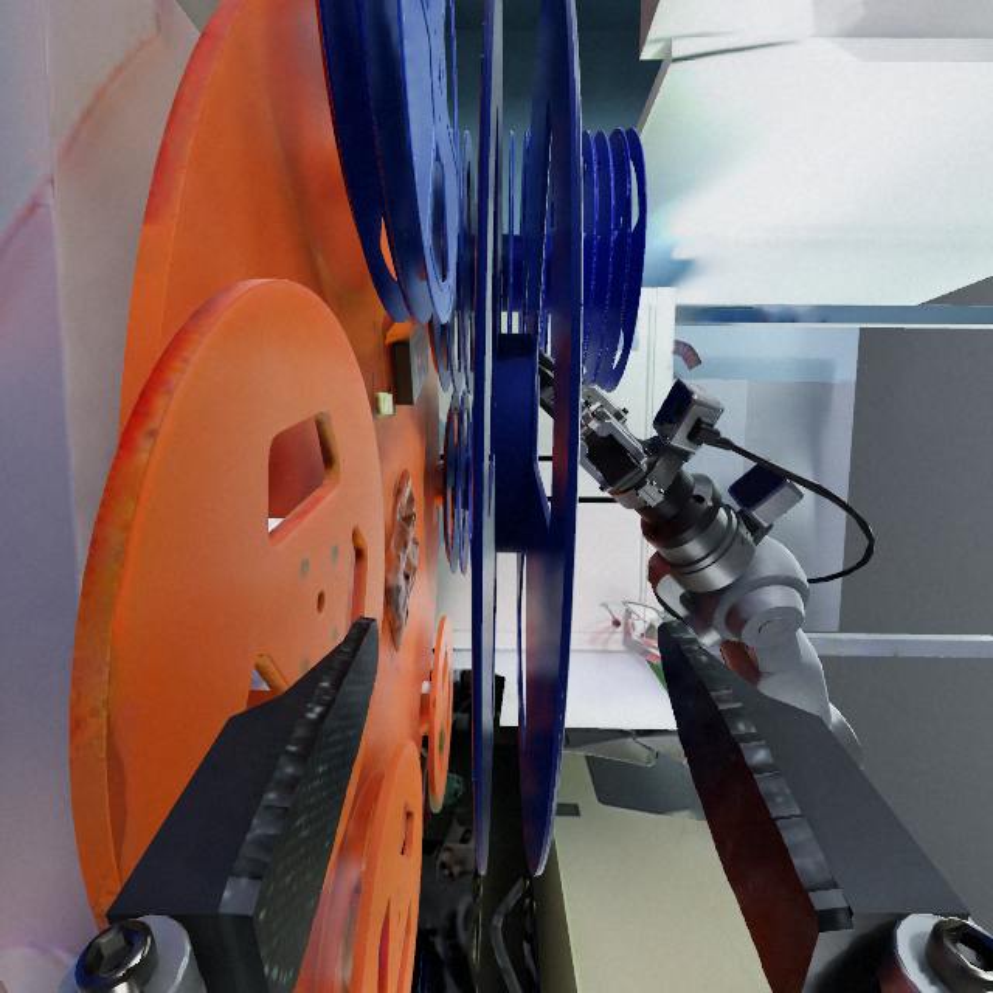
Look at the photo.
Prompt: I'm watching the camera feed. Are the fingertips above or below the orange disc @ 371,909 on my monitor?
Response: The fingertips appear above the orange disc @ 371,909 in the photo.

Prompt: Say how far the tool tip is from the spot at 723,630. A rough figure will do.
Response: I'd put it at 42 centimeters.

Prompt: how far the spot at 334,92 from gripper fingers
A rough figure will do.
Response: 28 centimeters, roughly.

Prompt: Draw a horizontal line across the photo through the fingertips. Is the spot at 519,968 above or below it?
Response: The spot at 519,968 appears below the fingertips in the photo.

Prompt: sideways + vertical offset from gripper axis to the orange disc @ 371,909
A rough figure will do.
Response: Adjust 9 centimeters left and 32 centimeters down.

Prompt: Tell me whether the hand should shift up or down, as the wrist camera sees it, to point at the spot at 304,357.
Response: Up, in the image.

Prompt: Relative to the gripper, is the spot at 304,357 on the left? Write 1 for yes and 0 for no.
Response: 1

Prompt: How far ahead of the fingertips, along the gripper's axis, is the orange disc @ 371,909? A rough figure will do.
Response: 15 centimeters or so.

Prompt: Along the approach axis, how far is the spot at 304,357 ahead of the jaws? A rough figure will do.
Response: Looks like 14 centimeters.

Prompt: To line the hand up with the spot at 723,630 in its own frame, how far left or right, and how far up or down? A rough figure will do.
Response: Move 19 centimeters right and 21 centimeters down.

